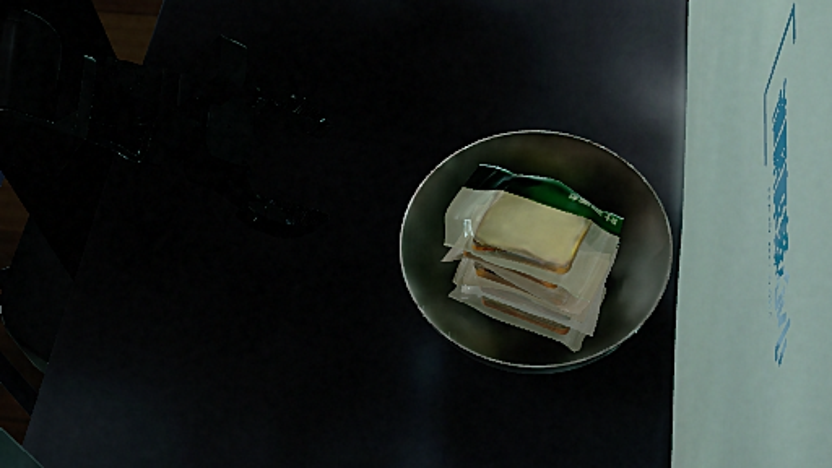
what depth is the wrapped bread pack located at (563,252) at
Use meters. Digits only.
1.188

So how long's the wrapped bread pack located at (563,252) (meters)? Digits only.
0.174

